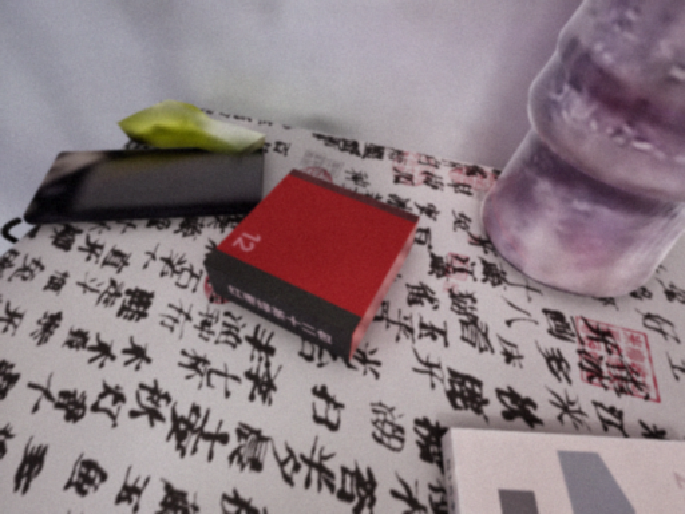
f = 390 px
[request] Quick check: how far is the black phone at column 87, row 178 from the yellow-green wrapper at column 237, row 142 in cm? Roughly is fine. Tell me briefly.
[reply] About 12 cm, straight-line.
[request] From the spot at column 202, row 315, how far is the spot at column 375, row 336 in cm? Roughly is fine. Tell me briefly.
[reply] It's about 11 cm.
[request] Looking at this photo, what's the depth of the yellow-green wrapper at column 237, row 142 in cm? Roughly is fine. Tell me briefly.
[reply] The yellow-green wrapper at column 237, row 142 sits about 33 cm away.
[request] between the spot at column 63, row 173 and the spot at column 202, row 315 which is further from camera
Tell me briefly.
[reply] The spot at column 63, row 173 is the more distant one.
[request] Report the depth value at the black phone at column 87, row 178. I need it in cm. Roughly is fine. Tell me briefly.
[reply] I'd estimate 31 cm.
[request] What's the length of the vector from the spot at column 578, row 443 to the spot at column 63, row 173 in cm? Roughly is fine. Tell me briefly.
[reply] Close to 39 cm.
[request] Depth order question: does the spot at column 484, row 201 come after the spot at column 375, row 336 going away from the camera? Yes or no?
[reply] Yes
